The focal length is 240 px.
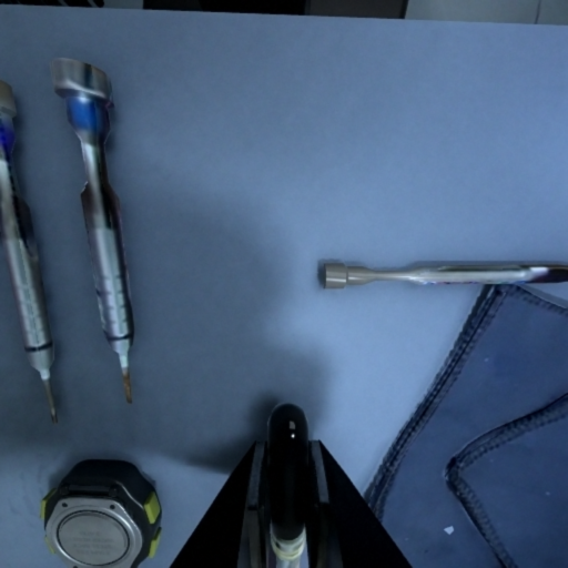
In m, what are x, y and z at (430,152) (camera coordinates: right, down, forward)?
(0.044, -0.039, 0.073)

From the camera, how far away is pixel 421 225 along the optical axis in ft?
0.253

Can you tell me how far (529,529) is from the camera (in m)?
0.091

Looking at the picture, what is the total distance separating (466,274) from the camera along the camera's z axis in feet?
0.247

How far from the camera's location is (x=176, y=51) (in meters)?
0.068

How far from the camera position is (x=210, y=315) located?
0.083 m

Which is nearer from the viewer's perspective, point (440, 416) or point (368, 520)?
point (368, 520)

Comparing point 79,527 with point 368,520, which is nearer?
point 368,520

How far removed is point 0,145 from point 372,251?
0.110m

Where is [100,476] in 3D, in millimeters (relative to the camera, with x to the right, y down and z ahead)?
(-66, 69, 87)

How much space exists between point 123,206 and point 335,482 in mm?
104

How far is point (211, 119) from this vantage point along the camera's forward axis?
71mm

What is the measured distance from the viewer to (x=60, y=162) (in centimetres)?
7.4

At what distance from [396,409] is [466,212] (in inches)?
2.85

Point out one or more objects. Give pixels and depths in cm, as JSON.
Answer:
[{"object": "watch component", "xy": [83, 523], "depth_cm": 8.7}, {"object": "precision screwdriver", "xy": [32, 335], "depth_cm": 7.7}]

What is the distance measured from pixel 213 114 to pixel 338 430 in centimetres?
11.5

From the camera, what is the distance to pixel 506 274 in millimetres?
75

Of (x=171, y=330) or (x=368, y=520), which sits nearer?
(x=368, y=520)
